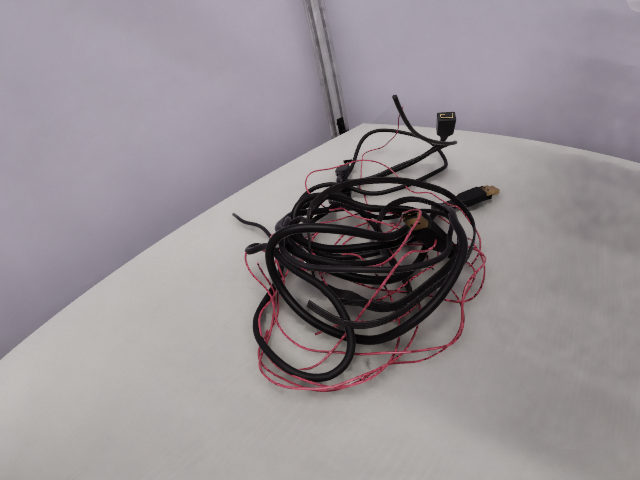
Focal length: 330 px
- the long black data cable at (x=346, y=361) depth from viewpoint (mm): 171
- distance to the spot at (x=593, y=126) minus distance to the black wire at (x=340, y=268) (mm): 152
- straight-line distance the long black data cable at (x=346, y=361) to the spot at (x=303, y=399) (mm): 32
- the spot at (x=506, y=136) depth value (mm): 431
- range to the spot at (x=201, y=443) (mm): 147
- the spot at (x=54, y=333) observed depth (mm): 243
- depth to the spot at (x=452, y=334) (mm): 179
